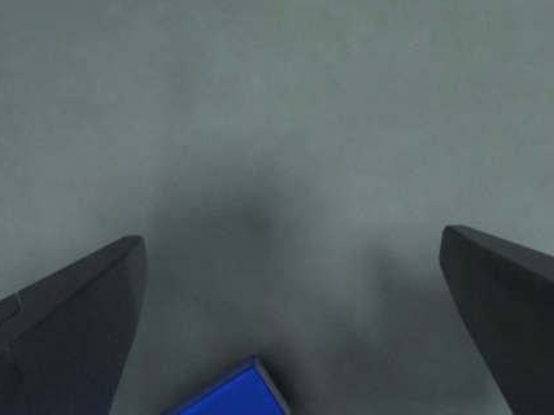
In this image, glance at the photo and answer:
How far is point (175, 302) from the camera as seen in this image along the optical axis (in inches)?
6.94

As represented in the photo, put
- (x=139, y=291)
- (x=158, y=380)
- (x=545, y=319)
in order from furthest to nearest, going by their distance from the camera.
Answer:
1. (x=158, y=380)
2. (x=139, y=291)
3. (x=545, y=319)

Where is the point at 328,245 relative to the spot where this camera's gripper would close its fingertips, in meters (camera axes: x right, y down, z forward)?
(0.016, 0.004, 0.067)

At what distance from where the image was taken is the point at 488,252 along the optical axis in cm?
9.0

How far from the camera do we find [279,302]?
7.00 inches

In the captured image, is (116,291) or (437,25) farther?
(437,25)

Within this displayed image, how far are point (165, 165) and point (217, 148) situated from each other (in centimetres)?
2.1

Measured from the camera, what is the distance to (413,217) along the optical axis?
0.180 metres

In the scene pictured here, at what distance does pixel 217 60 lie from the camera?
177 millimetres

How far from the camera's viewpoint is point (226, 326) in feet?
0.580

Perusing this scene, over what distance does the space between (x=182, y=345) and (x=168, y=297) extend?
19mm

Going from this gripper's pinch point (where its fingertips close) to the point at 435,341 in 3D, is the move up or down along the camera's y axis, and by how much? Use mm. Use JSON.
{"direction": "down", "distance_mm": 41}

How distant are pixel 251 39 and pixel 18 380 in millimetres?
149

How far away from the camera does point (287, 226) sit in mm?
178

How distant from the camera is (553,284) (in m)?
0.074

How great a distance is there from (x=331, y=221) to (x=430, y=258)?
1.60 inches

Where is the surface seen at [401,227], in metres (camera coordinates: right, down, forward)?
(0.048, 0.008, 0.180)

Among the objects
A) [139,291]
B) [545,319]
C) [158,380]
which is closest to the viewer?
[545,319]

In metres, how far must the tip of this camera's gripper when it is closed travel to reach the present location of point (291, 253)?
0.067

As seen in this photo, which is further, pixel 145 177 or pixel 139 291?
pixel 145 177

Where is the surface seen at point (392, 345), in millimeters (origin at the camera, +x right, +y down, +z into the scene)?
(44, 53, 179)

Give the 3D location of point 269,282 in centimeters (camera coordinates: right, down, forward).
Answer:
(-0.3, 2.9, 17.8)

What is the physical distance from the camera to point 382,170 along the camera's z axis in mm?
179

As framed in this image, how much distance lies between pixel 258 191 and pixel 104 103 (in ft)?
0.223

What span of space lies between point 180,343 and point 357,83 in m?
0.120

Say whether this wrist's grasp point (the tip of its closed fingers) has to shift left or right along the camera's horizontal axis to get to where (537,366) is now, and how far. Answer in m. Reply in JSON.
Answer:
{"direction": "right", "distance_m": 0.040}

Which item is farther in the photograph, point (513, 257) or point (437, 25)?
point (437, 25)
